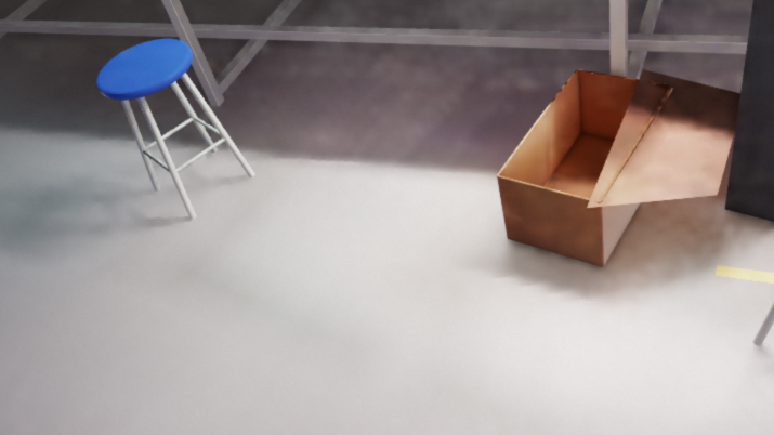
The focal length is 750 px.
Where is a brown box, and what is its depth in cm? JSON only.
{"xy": [595, 166], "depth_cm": 212.9}
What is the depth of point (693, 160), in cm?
180.8
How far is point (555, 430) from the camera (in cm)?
160.0
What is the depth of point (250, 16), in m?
3.20
